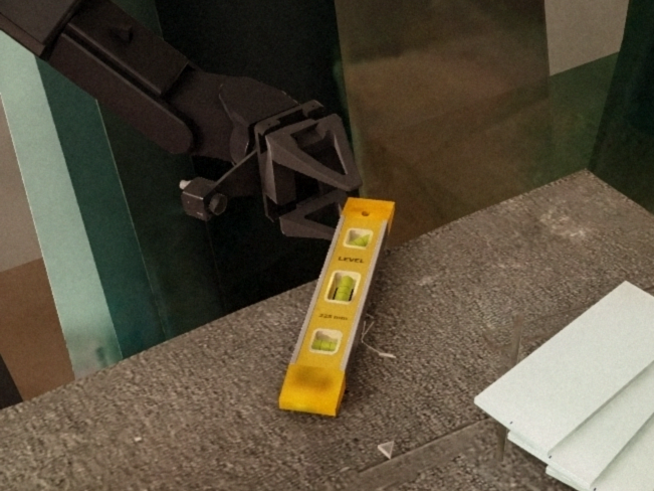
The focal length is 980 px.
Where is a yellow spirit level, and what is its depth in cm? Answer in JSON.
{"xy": [303, 392], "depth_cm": 65.7}
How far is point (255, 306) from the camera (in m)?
0.741
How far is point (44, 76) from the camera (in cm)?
128.6
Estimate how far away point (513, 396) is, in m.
0.618
